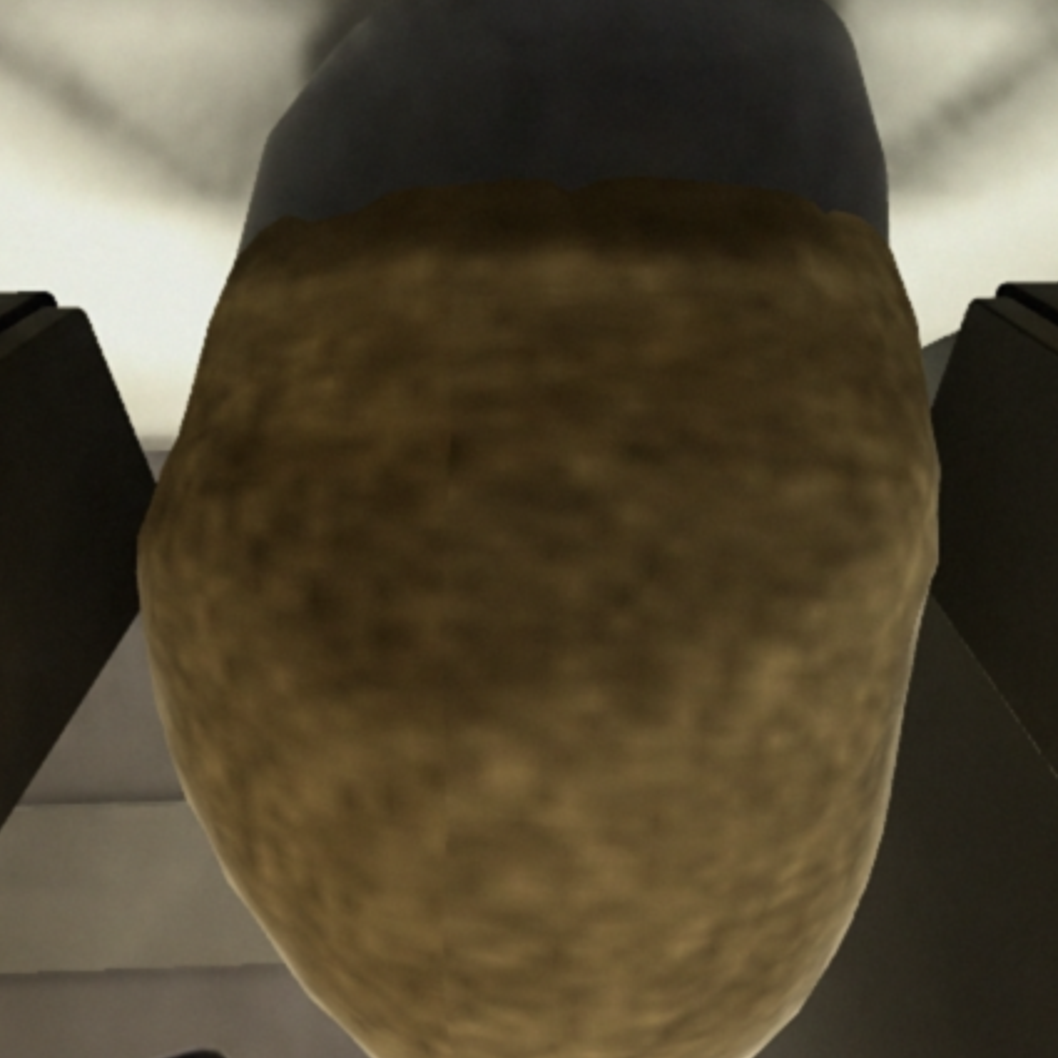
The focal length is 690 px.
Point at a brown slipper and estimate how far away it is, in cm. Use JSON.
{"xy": [593, 489], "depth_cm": 3.5}
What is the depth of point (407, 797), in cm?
3.6
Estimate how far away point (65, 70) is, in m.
0.061
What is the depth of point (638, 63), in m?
0.042
